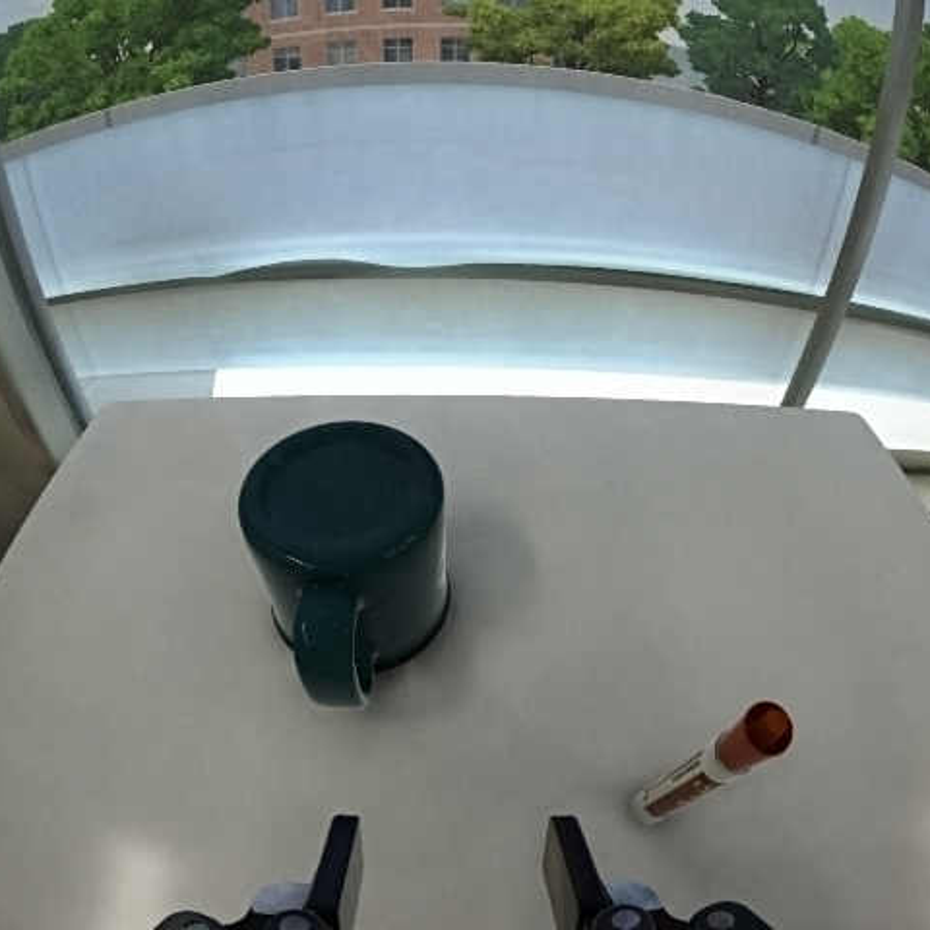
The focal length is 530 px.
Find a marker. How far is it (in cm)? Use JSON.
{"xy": [704, 762], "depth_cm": 14.9}
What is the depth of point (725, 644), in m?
0.269
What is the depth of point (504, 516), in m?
0.344
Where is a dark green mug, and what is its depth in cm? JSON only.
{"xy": [351, 498], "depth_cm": 23.2}
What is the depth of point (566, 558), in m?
0.318
